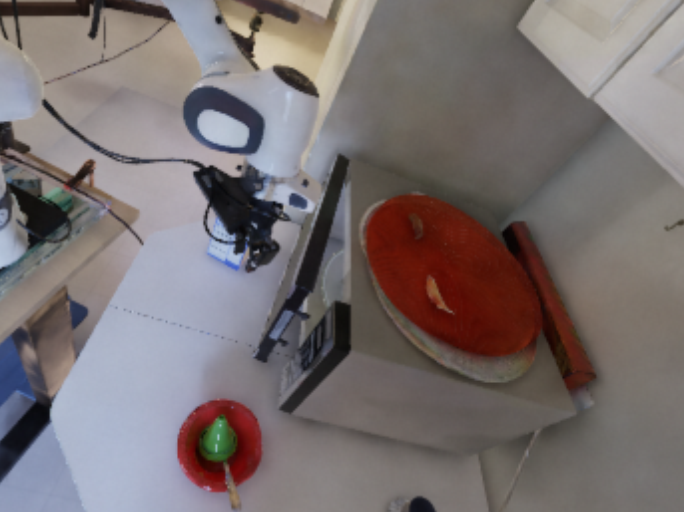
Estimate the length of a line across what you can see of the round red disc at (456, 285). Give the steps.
True size ≈ 37.3 cm
Edges: (367, 226), (532, 335)
Apparent size = √((532 − 367)² + (335 − 226)²) = 198 px
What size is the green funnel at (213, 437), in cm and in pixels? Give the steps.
True size ≈ 6.6 cm
Edges: (205, 427), (230, 456)
Apparent size = √((230 − 205)² + (456 − 427)²) = 38 px
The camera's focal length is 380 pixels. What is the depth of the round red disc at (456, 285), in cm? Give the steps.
Distance = focal length × true size / apparent size = 380 × 37.3 / 198 = 71.6 cm
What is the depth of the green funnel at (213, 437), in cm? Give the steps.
Distance = focal length × true size / apparent size = 380 × 6.6 / 38 = 66.0 cm
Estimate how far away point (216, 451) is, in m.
0.658
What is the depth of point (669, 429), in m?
0.559
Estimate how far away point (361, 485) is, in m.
0.745
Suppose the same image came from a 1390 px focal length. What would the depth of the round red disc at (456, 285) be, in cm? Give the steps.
Distance = focal length × true size / apparent size = 1390 × 37.3 / 198 = 261.9 cm
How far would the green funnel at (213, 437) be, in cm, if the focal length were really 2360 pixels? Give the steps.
Distance = focal length × true size / apparent size = 2360 × 6.6 / 38 = 409.9 cm
